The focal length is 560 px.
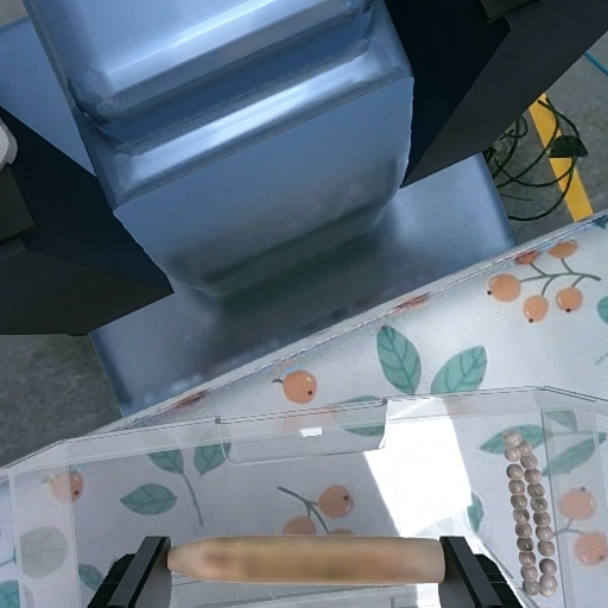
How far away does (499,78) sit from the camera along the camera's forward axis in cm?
48.7

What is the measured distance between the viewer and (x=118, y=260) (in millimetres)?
587

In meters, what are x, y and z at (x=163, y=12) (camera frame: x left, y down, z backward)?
(0.088, -0.182, -0.348)

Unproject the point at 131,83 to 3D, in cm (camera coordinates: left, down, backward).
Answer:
(10.9, -13.9, -35.4)

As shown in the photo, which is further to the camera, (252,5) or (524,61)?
(524,61)

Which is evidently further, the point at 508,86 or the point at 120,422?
the point at 508,86

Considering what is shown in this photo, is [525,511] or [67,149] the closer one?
[525,511]

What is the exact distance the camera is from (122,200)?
430 millimetres

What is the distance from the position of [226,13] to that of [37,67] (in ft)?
2.007

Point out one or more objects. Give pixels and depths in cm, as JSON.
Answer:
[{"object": "wooden peg", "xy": [331, 550], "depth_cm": 16.4}, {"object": "bead bracelet", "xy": [527, 571], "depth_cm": 22.5}]

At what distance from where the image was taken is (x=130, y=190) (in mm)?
425

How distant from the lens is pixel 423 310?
0.368 meters

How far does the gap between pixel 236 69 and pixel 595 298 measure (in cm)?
28.2

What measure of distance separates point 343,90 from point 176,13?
136mm

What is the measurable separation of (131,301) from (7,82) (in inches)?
15.83

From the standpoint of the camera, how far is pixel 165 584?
16.4 cm

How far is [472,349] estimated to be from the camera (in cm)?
36.6

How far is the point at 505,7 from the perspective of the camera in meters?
0.373
